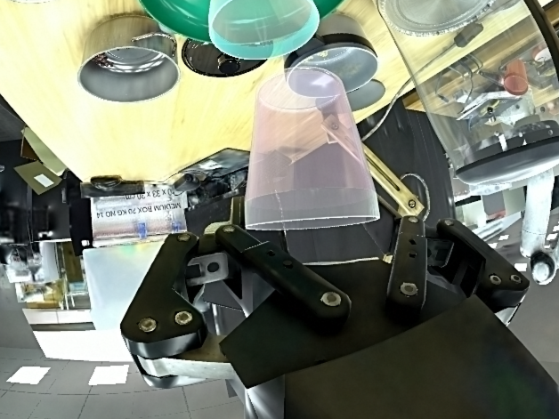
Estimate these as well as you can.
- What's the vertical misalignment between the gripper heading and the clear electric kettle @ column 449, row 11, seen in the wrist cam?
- 5.5 inches up
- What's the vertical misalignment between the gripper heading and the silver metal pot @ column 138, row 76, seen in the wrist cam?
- 3.5 inches up
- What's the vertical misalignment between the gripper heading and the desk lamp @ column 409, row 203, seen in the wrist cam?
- 4.7 inches down
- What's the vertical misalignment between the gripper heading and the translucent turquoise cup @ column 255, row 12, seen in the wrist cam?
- 5.3 inches up
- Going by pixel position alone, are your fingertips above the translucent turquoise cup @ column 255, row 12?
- no
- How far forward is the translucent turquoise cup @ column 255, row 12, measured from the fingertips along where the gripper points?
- around 3.5 inches
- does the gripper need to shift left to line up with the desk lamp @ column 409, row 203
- no
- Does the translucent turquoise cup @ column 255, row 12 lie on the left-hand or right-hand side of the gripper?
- left
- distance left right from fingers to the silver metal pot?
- 7.2 inches left
